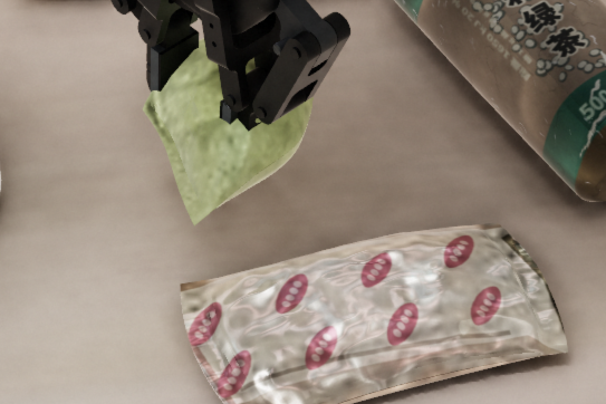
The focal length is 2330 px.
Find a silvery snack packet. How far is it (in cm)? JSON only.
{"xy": [462, 297], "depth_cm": 99.5}
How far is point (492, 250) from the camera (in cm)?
102.3
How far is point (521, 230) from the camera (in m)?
1.057
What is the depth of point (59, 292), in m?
1.016
